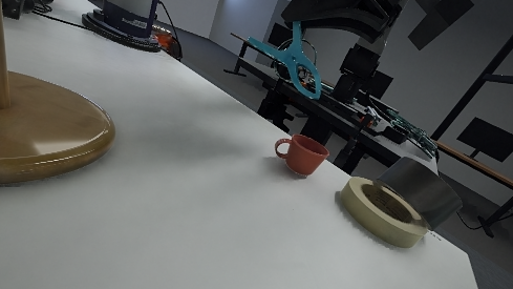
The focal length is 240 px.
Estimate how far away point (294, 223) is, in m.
0.244
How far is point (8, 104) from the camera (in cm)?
18.7
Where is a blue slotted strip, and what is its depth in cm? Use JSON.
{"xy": [292, 59], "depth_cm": 31.3}
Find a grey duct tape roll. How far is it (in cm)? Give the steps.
Pixel: (426, 185)
Opposite edges: (409, 204), (436, 174)
Apparent span = √((436 − 409)² + (204 − 174)²) = 40 px
Real span ≈ 5.0 cm
Depth = focal length × real span ÷ apparent span = 240 × 5.0 ÷ 40 = 30.0 cm
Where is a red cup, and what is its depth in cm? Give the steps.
Pixel: (298, 153)
Opposite edges: (288, 138), (317, 168)
Apparent span = √((317 − 288)² + (168 − 138)²) = 42 px
Real span ≈ 5.7 cm
Depth = focal length × real span ÷ apparent span = 240 × 5.7 ÷ 42 = 32.6 cm
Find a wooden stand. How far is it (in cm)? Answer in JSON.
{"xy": [46, 141], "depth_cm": 17.5}
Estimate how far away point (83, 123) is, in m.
0.211
